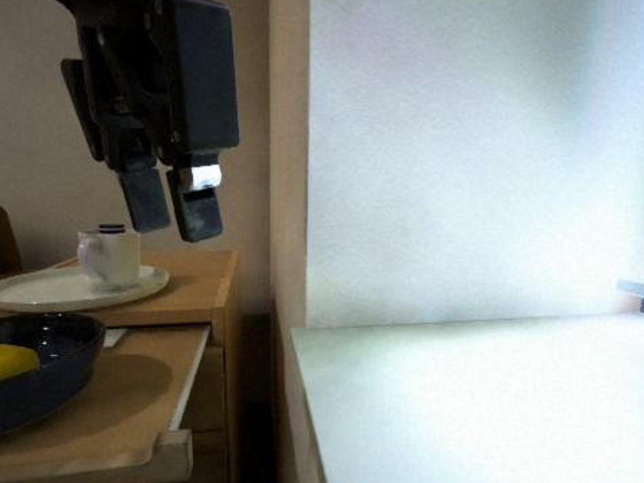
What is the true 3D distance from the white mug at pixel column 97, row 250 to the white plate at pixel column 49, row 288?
123 mm
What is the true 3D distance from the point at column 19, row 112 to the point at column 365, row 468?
1413 mm
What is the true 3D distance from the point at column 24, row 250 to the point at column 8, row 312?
795 mm
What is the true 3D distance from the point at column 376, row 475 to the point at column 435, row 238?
271 mm
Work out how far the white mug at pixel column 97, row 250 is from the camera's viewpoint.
649 mm
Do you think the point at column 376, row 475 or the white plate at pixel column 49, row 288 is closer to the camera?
the point at column 376, row 475
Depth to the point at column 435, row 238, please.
408 mm
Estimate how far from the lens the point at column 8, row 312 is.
575 mm
